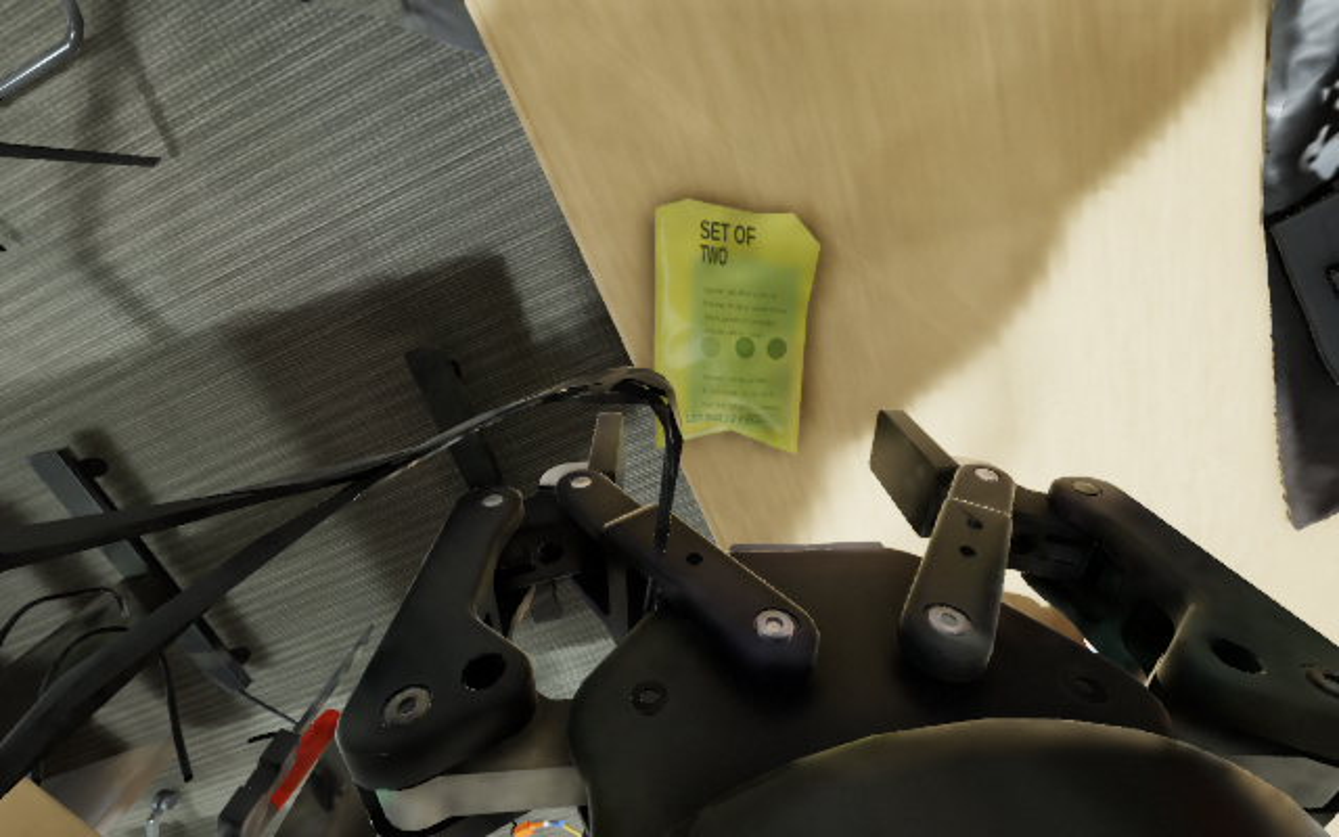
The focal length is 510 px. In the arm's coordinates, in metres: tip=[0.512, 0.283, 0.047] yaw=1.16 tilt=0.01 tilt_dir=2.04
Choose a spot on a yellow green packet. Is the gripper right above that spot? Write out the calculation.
Yellow green packet: at (752, 308)
Going straight down, the gripper lands at: (729, 385)
Gap right in the image ≈ 0.007 m
Gap up in the image ≈ 0.031 m
Image right, in the arm's axes = (cos(yaw), sin(yaw)) = (cos(1.16), sin(1.16)) = (0.399, 0.917)
Image up, in the arm's axes = (-sin(yaw), cos(yaw)) = (-0.917, 0.399)
Move = gap right * image right + gap up * image up = 0.007 * (0.399, 0.917) + 0.031 * (-0.917, 0.399) = (-0.026, 0.019) m
Target = tip + move = (0.512, 0.283) + (-0.026, 0.019) = (0.486, 0.302) m
Distance to move = sqrt((-0.026)^2 + 0.019^2) = 0.032 m
Lined up (within 0.02 m)? 0.032 >= 0.02, so no
